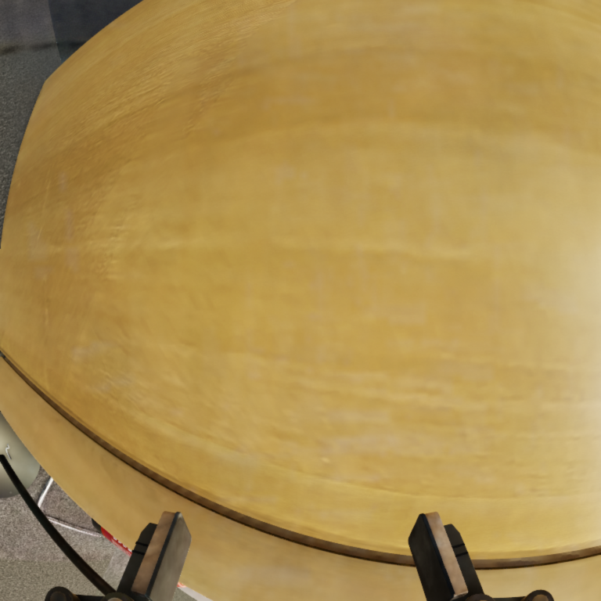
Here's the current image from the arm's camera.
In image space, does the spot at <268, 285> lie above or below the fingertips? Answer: Above.
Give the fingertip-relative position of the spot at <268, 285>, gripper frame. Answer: Left: 3 cm, up: 5 cm, forward: 19 cm.
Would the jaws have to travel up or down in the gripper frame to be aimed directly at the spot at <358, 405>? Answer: Down.
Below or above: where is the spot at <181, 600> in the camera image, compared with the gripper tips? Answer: Below.
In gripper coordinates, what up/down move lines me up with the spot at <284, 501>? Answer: Down: 17 cm.
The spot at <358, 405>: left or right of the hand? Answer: Right.
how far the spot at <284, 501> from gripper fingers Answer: 21 cm.
